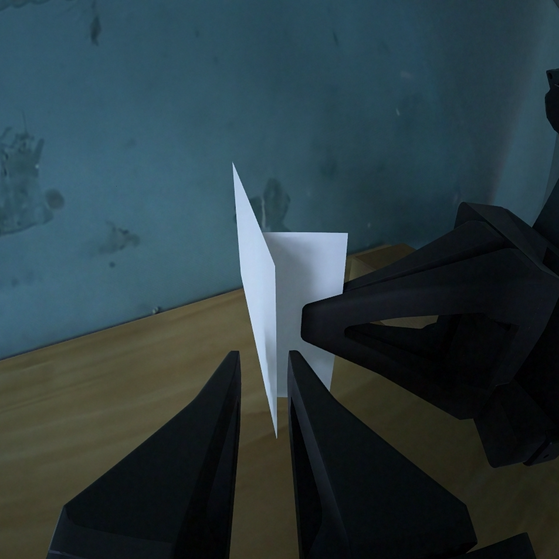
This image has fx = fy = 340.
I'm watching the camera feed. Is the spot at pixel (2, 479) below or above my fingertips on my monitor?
Below.
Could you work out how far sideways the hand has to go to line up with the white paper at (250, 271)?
Left: 0.006 meters.
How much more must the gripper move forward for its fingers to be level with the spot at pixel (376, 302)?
0.006 meters.
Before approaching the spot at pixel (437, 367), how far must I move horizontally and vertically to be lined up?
Right: 0.069 meters, then down: 0.010 meters.
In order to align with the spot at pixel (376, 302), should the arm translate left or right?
Right.
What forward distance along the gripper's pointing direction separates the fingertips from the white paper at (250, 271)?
0.056 meters.
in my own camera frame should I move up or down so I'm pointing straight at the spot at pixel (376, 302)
Up.
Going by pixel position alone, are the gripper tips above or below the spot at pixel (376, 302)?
Below.
